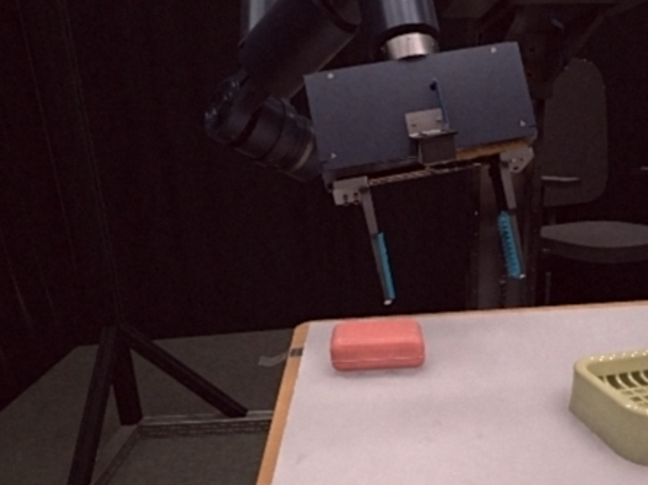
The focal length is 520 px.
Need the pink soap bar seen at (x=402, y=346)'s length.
0.076 m
